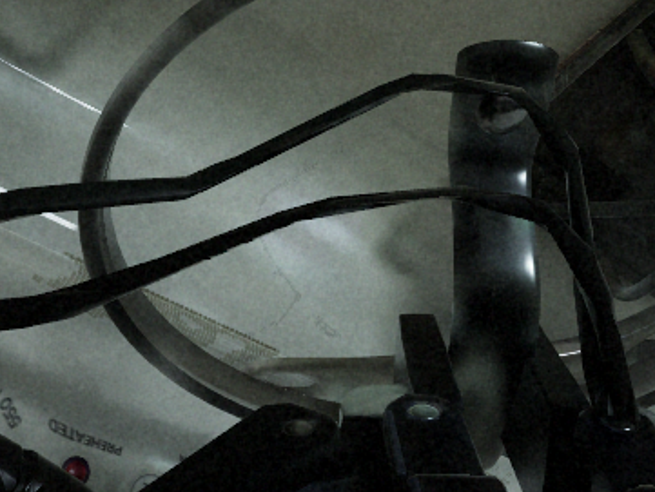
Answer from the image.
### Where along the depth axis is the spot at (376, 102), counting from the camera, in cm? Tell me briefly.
In camera coordinates, the spot at (376, 102) has a depth of 10.6 cm.

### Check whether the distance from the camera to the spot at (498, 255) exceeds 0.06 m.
yes

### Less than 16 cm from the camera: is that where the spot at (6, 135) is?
no

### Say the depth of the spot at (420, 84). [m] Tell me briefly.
Relative to the camera, the spot at (420, 84) sits at a depth of 0.109 m.

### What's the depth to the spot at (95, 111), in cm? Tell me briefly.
The camera is separated from the spot at (95, 111) by 37.1 cm.

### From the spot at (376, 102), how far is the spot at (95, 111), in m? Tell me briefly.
Going straight from the spot at (376, 102) to the spot at (95, 111) covers 0.290 m.

